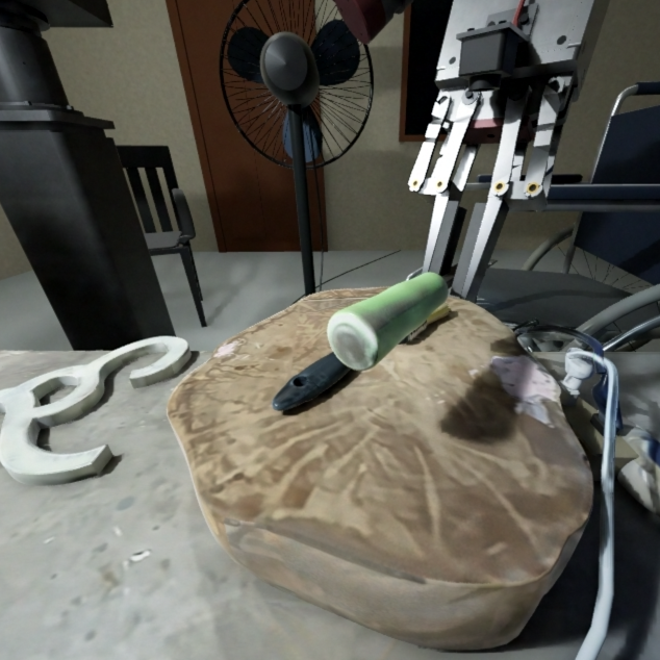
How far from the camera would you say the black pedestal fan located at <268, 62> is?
69.2 centimeters.

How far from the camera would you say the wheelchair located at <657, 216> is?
64.8 centimeters.

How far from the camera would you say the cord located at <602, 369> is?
21.4 centimeters.

